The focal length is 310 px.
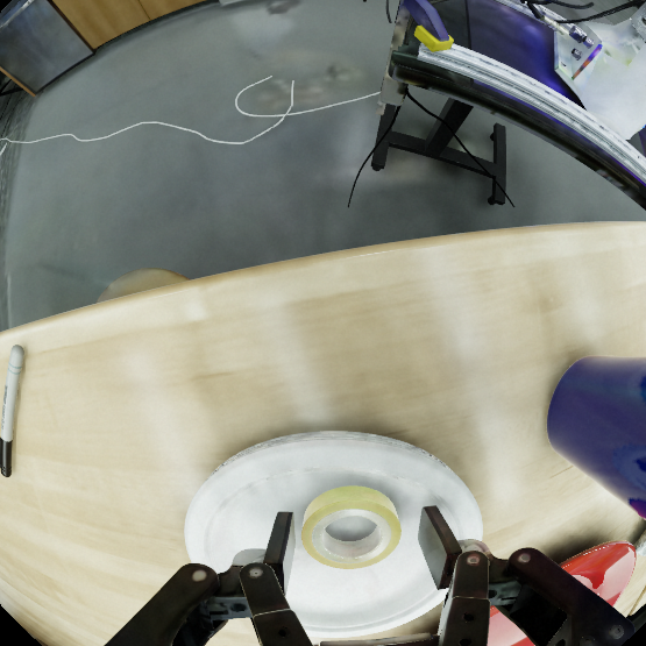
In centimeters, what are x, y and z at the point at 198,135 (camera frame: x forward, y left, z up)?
(107.6, 54.8, 80.2)

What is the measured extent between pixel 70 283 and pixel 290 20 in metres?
1.758

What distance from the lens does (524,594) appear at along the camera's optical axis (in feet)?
0.193

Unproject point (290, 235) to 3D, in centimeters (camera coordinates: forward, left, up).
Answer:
(107.1, 11.9, 31.4)

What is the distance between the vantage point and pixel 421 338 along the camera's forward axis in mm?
137

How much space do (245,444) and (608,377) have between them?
180 mm

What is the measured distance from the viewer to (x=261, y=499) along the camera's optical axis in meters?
0.129

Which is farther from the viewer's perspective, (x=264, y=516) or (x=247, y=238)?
(x=247, y=238)

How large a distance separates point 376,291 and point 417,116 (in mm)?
1302

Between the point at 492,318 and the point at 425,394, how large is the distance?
0.051 m

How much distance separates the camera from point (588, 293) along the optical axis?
134 mm

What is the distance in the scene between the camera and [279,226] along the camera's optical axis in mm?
1071

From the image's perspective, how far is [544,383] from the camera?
0.445ft

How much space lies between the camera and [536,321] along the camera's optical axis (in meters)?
0.135

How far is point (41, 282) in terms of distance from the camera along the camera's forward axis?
43.82 inches

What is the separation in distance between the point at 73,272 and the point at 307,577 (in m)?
1.568

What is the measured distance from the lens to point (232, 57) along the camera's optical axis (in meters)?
1.066

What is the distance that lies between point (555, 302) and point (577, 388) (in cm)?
4.9

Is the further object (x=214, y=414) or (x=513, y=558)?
(x=214, y=414)

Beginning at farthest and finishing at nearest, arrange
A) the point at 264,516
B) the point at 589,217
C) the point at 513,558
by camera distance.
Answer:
the point at 589,217, the point at 264,516, the point at 513,558

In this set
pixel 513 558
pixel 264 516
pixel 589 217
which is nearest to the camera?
pixel 513 558

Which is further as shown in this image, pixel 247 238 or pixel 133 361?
pixel 247 238

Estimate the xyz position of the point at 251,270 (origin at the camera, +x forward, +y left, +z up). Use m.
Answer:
(0.140, 0.034, 0.024)
